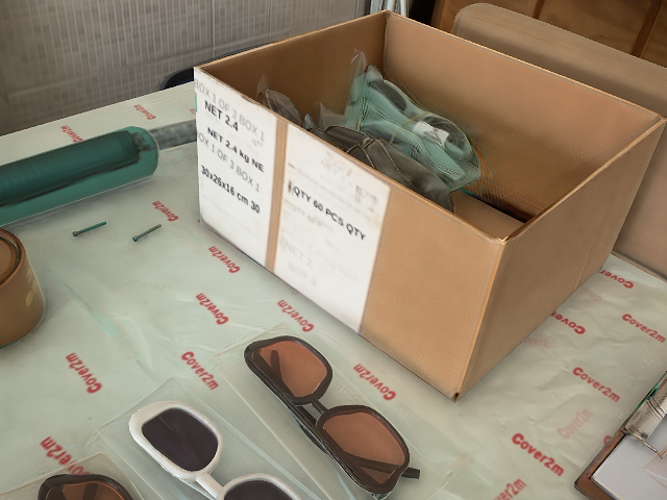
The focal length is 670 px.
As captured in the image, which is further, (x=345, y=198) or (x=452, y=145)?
(x=452, y=145)

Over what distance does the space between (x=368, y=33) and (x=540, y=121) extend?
0.655 feet

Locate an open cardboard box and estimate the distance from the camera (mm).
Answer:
(520, 238), 420 mm

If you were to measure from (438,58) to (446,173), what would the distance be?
0.131 metres

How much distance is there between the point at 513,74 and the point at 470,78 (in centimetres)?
4.6

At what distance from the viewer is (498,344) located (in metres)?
0.505

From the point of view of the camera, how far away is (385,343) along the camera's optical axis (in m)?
0.529

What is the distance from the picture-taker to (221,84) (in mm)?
533

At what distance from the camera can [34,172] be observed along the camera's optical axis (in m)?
0.599

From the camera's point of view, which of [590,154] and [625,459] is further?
[590,154]

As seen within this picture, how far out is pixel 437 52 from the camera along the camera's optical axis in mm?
682

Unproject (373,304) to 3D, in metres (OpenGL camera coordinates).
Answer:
(0.031, -0.042, -0.517)

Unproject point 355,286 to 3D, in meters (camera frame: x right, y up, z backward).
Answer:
(0.017, -0.029, -0.523)

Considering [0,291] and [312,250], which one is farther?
[312,250]

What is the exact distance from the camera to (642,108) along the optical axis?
566mm

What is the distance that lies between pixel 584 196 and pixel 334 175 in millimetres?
180

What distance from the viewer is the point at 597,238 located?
22.51 inches

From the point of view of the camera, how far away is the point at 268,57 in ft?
1.983
